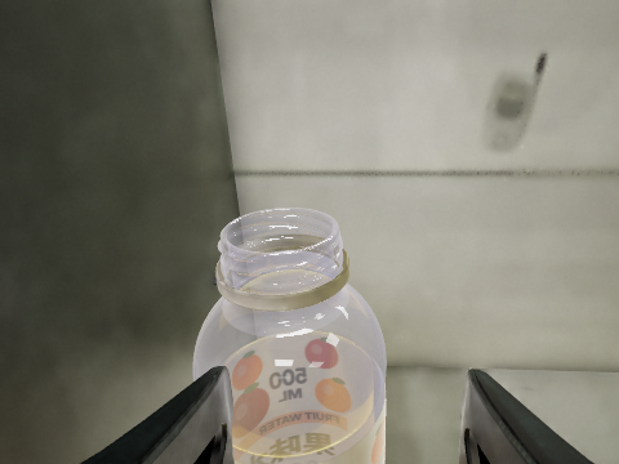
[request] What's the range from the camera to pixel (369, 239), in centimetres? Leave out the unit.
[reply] 30.3
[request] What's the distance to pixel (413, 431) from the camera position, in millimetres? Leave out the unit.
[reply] 285
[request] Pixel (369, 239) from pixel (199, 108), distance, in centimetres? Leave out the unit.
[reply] 13.9
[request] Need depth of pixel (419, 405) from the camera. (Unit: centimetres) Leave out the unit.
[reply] 30.5
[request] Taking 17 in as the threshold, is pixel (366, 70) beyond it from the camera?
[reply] No.
